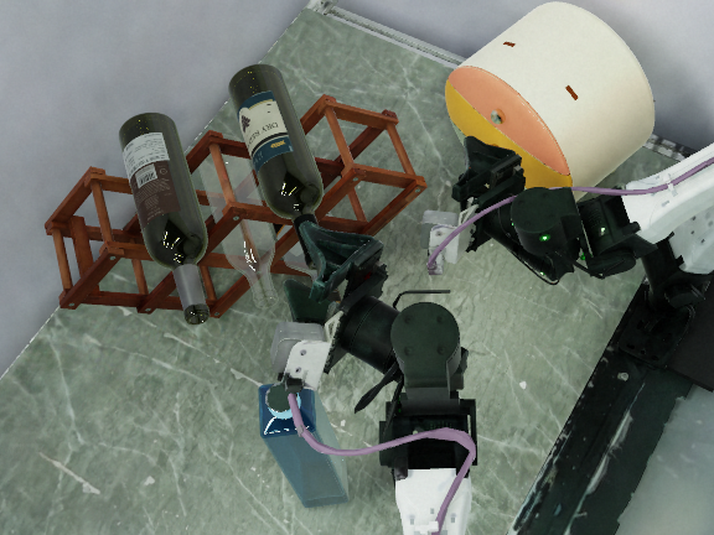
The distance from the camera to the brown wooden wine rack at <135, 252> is 47.2 in.
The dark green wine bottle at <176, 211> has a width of 2.9 in.
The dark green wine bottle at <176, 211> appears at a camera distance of 46.0 in.
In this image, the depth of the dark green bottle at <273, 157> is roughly 47.2 in.
